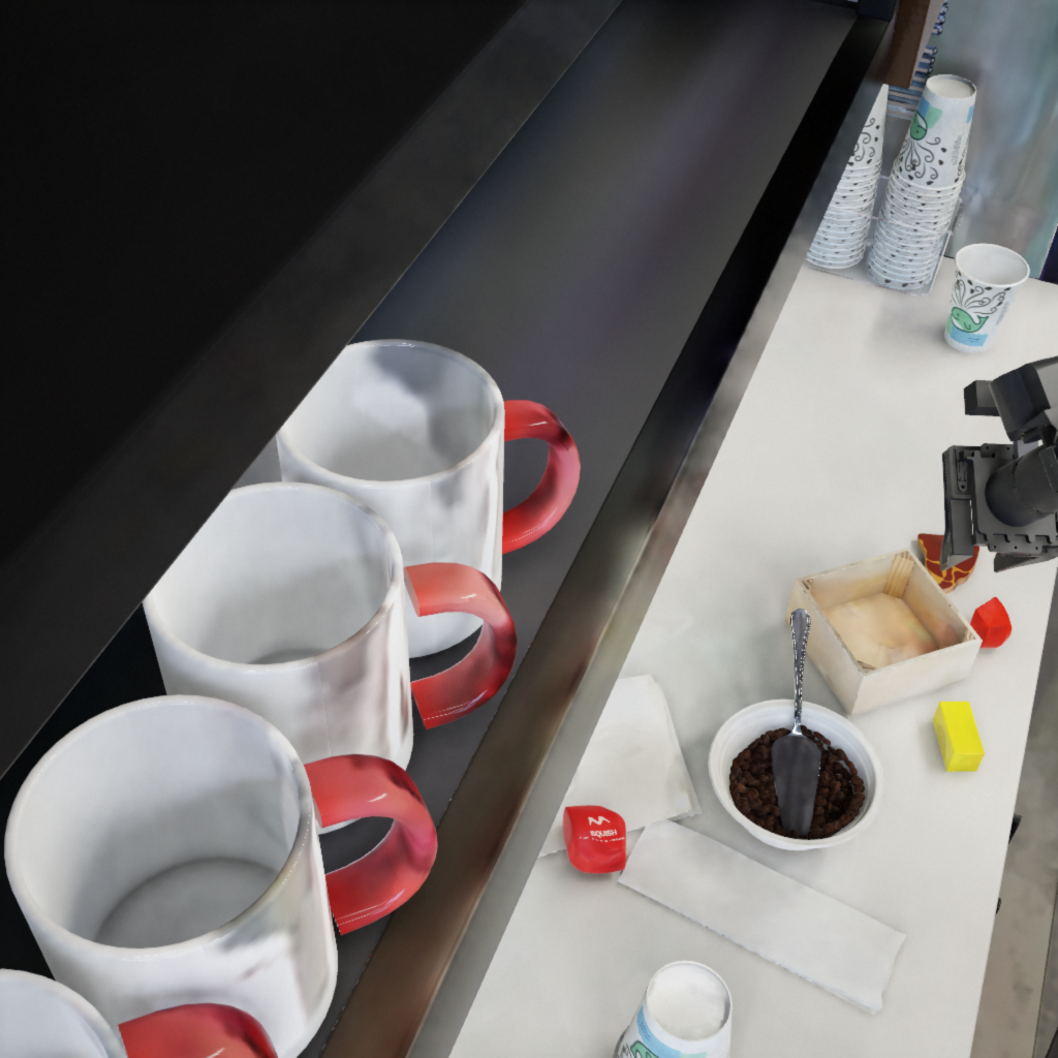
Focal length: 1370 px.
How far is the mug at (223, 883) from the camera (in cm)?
41.7
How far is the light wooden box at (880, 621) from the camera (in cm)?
137.0
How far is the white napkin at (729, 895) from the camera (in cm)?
114.0
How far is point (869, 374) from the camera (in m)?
1.693
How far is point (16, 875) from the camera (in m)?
0.360
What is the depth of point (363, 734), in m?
0.447
